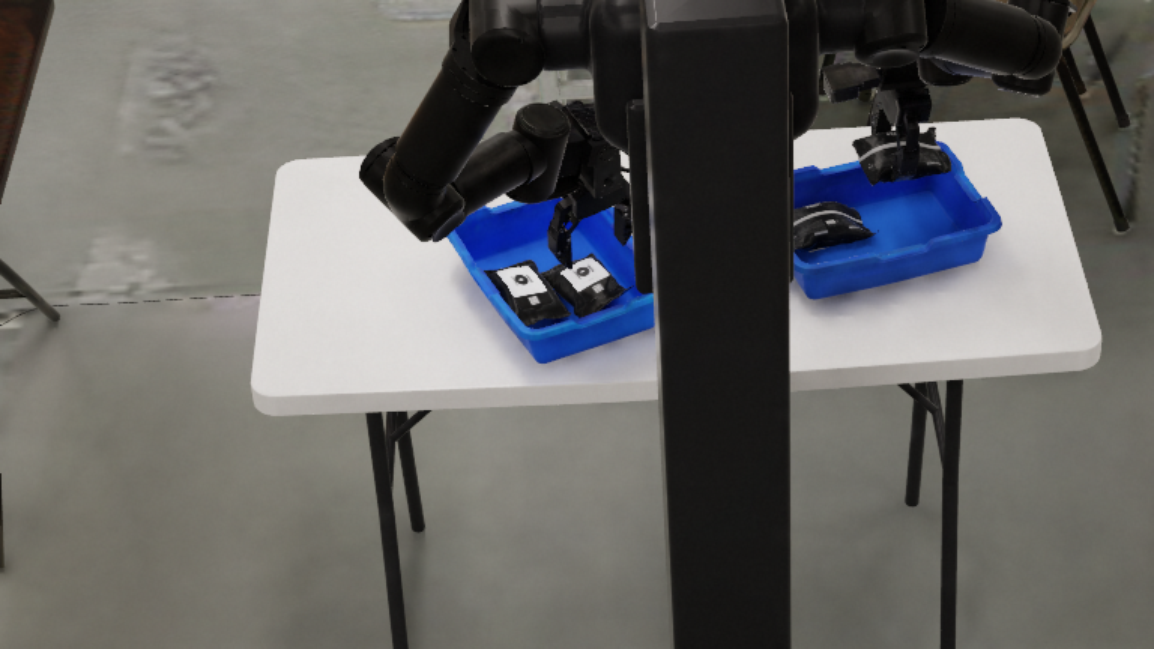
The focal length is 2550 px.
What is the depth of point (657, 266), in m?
2.840
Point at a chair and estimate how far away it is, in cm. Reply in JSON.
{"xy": [1120, 220], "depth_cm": 498.3}
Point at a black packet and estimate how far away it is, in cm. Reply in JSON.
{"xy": [882, 146], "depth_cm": 367.9}
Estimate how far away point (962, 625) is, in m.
4.195
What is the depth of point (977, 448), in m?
4.533
